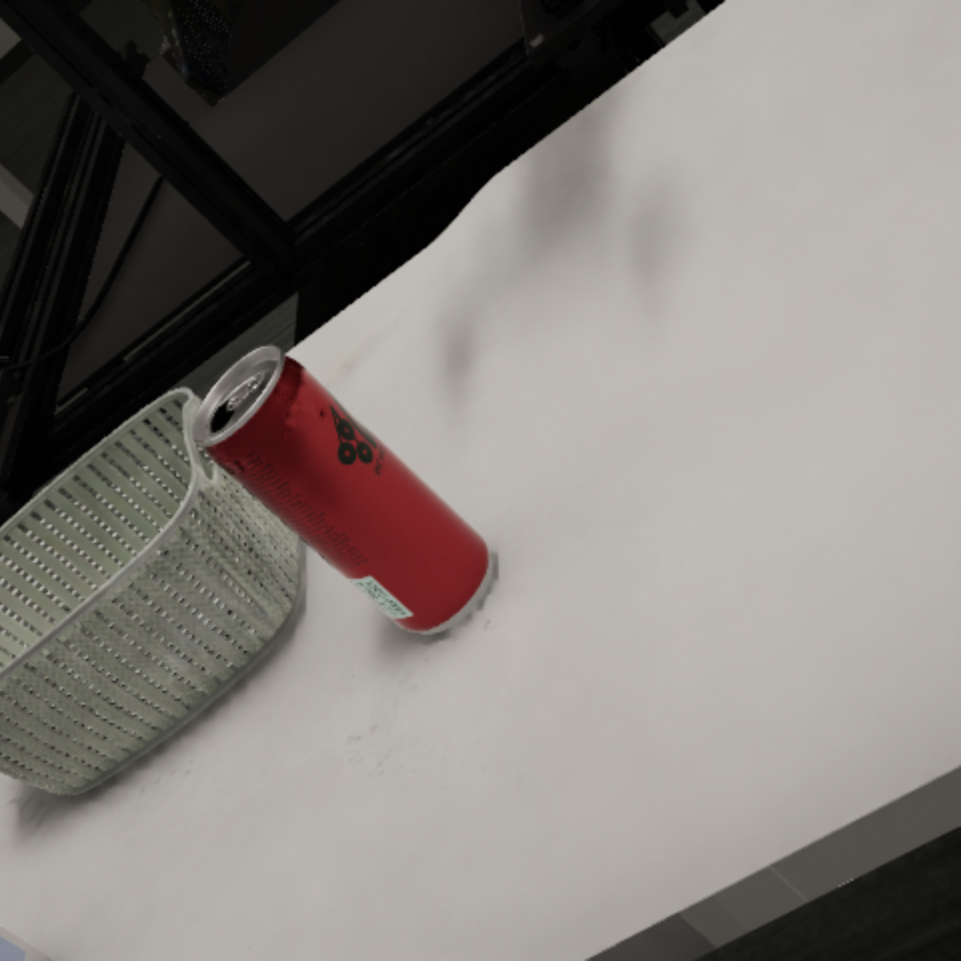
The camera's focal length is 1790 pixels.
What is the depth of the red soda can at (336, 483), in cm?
80.3
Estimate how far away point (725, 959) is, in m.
1.581
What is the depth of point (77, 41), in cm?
119.7
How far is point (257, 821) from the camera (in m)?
0.824
